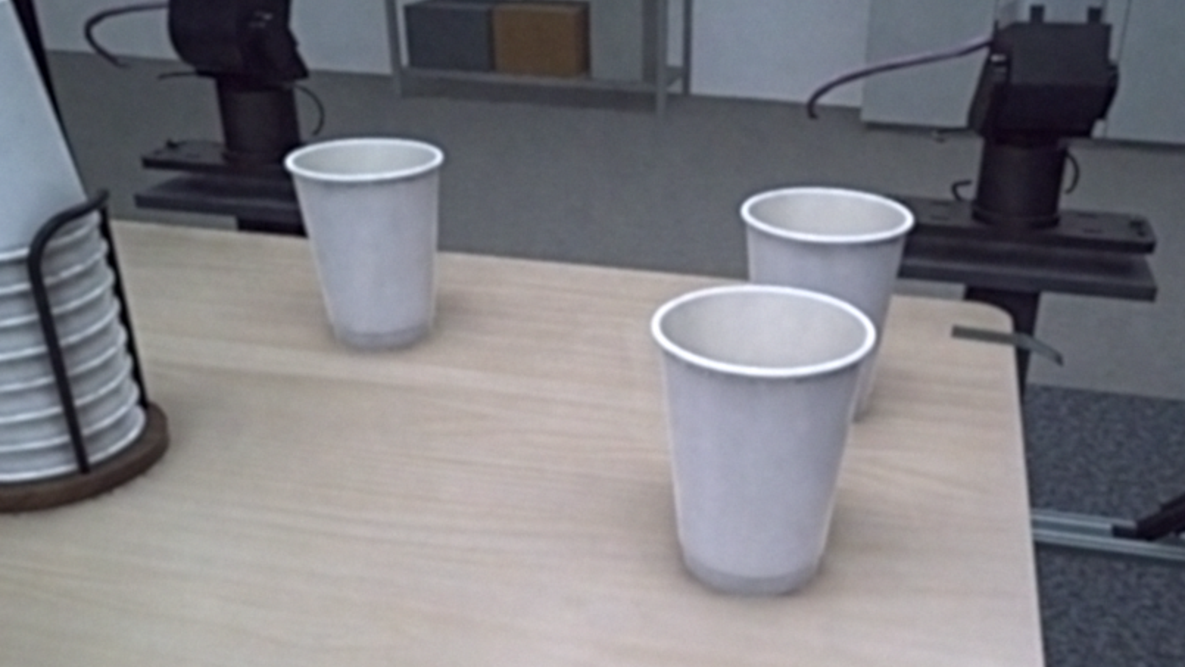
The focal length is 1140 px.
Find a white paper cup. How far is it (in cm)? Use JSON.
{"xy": [339, 181], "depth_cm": 62.9}
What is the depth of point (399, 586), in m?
0.476
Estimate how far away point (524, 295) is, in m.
0.780
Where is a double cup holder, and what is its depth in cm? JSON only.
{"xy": [61, 489], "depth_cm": 51.9}
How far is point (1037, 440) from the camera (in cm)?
214.5
